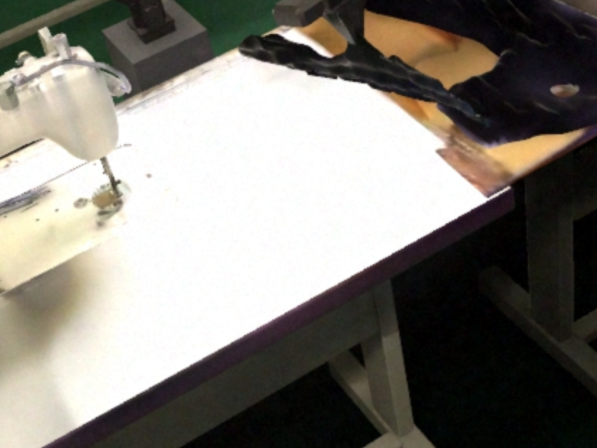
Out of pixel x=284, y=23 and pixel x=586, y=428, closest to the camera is pixel x=284, y=23.
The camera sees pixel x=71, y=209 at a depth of 4.8 ft.
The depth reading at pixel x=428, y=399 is 6.7 ft.
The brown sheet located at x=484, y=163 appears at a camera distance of 4.6 ft.
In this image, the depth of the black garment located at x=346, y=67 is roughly 4.9 ft.
